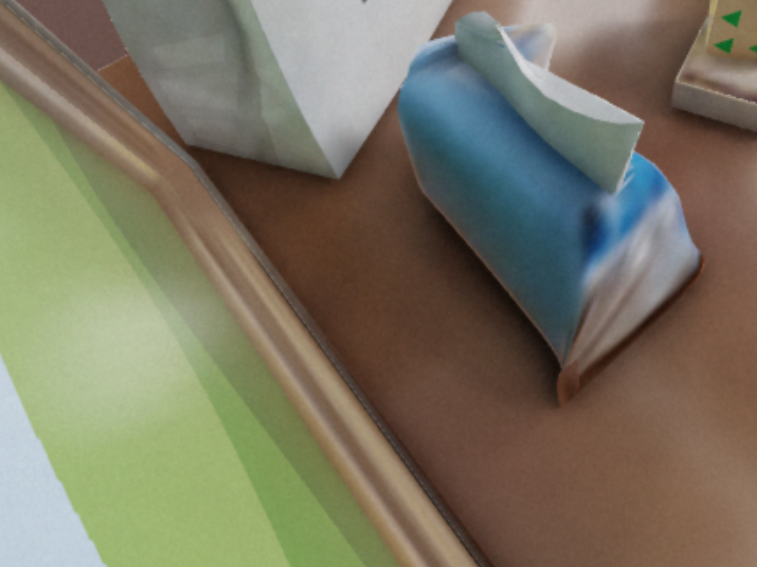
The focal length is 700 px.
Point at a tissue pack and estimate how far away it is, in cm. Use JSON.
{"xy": [547, 260], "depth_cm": 28.3}
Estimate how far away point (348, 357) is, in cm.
33.9
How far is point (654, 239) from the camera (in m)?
0.286
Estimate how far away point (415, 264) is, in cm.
36.2
